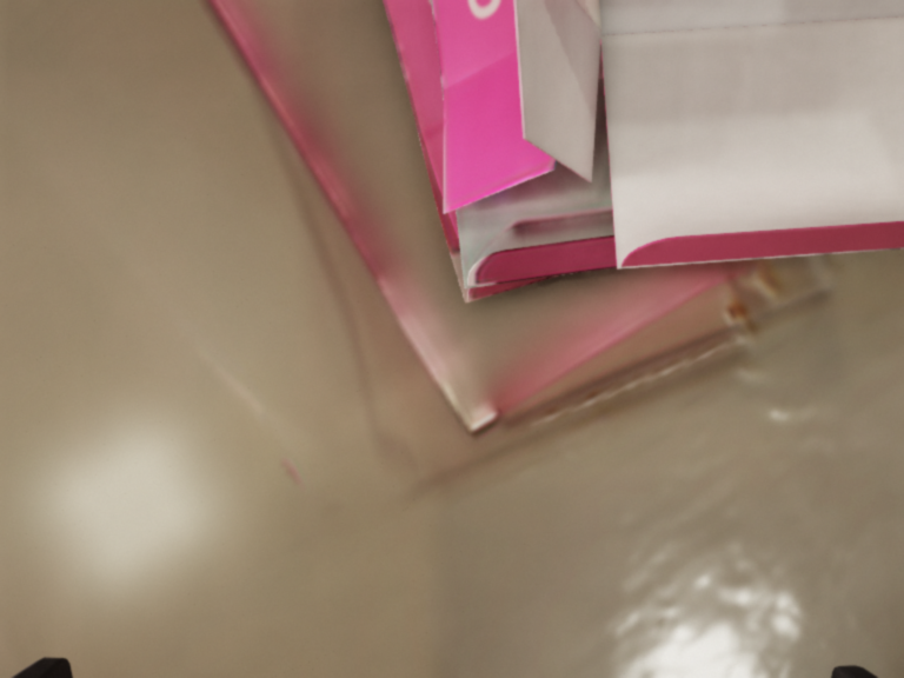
teleop check: sideways distance from claw to the spot at (715,150)? Use m.
Answer:
right: 0.052
Lateral shift needed to align the end effector with the spot at (517,145)? Use m.
Answer:
right: 0.014
Estimate the straight-line distance from the gripper tips to the spot at (696,35). Use m.
Answer:
0.132
